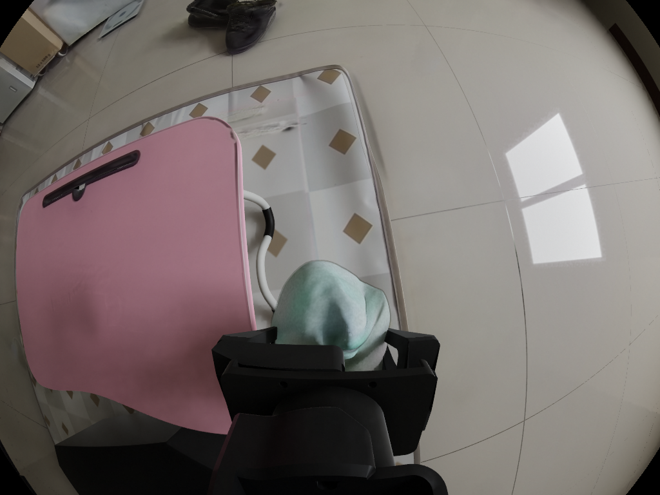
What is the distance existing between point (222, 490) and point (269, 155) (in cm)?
57.4

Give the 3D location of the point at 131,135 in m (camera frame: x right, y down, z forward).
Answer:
(-0.574, -0.324, 0.572)

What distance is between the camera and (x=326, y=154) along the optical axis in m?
0.531

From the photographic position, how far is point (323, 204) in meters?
0.523

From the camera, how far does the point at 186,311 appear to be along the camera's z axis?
261 mm

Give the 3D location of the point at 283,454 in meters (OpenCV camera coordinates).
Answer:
(-0.015, 0.065, 0.065)

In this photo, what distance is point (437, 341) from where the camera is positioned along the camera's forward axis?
135mm

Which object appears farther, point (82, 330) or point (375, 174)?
point (375, 174)

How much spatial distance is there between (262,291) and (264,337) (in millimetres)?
306

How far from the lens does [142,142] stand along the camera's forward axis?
0.286 meters

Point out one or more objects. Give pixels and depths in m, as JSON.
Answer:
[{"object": "black shoe", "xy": [255, 24], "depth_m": 0.550}]

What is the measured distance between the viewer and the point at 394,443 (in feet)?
0.380

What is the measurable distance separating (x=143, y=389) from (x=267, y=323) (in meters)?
0.287

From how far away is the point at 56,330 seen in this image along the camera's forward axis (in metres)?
0.264

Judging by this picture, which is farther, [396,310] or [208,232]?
[396,310]

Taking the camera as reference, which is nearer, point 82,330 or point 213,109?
point 82,330

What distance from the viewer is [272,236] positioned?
509 mm

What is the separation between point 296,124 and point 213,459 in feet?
2.130
